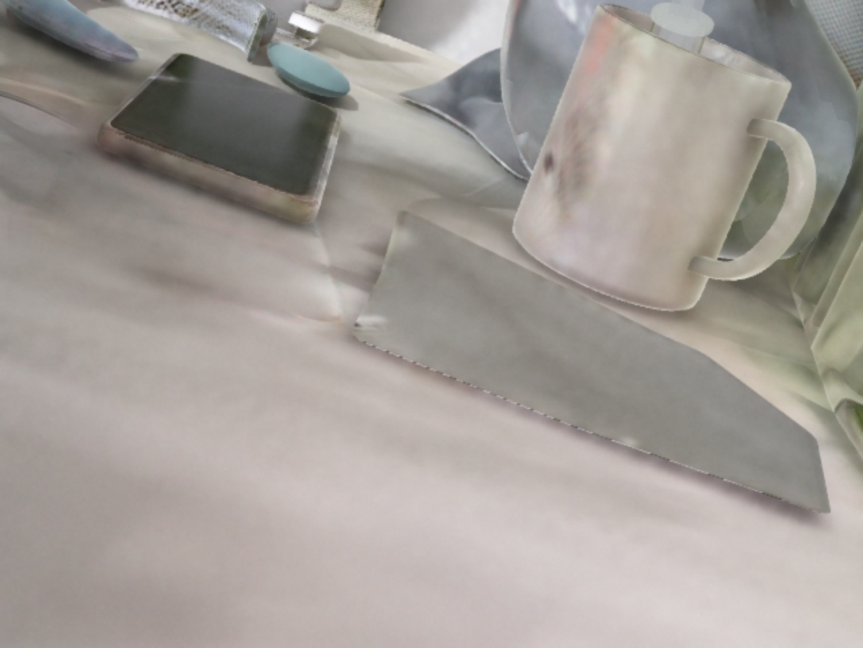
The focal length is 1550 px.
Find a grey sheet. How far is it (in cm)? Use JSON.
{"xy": [669, 408], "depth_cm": 51.3}
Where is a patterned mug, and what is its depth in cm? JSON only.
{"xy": [602, 222], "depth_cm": 61.3}
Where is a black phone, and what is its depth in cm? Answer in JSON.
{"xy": [228, 137], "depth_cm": 59.0}
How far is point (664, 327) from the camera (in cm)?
61.5
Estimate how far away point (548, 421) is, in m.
0.471
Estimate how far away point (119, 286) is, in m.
0.439
